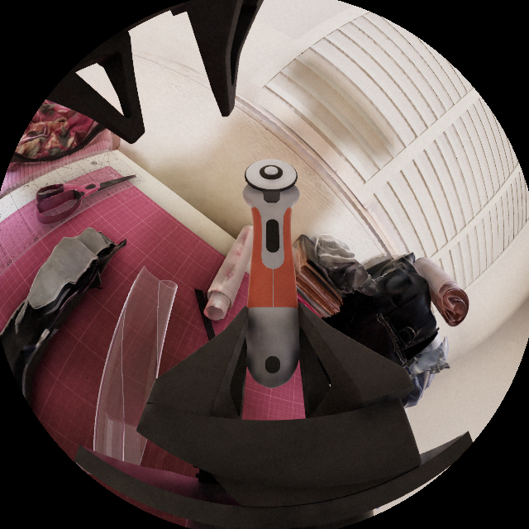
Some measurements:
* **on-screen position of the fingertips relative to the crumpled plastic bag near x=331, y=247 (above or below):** Below
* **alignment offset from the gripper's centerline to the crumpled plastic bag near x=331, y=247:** Right by 13 cm / down by 6 cm
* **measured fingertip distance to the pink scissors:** 31 cm
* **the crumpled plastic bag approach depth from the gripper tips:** 24 cm
